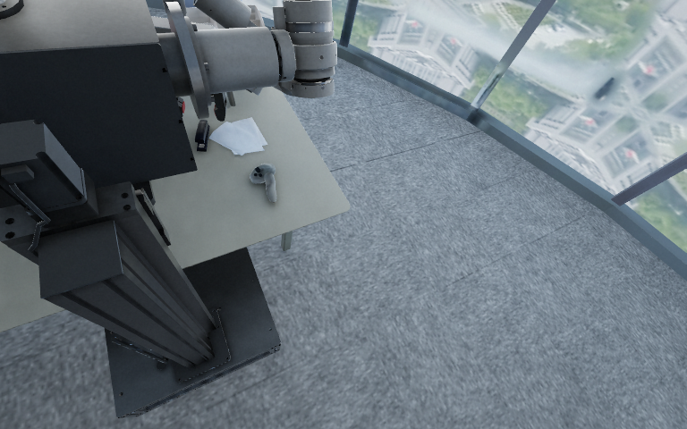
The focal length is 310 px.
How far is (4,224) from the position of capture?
372 mm

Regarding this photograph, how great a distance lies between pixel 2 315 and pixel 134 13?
796 millimetres

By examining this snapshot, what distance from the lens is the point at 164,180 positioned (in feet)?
3.25

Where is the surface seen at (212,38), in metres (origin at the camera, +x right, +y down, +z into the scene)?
(-0.198, -0.265, 0.472)

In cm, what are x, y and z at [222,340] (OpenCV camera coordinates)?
(-41.9, 43.4, 108.0)

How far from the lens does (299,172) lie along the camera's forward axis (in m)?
1.12

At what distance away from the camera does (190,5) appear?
1.16m

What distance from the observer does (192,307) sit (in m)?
0.81

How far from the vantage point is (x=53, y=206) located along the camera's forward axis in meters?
0.36

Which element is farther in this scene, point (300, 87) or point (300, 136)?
point (300, 136)

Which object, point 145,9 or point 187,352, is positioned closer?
point 145,9

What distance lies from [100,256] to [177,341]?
416 millimetres

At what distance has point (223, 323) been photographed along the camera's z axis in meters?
1.12

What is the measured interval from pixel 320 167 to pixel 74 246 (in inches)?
32.64

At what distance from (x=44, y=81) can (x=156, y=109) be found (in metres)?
0.11

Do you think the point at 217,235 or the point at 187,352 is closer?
the point at 187,352

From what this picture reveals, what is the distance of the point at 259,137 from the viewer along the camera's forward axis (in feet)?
3.81

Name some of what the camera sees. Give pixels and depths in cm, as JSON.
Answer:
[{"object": "dark stapler", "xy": [202, 136], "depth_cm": 104.4}, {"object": "grey game controller", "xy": [262, 175], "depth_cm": 104.6}, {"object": "white paper sheets", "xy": [248, 140], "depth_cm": 114.0}]
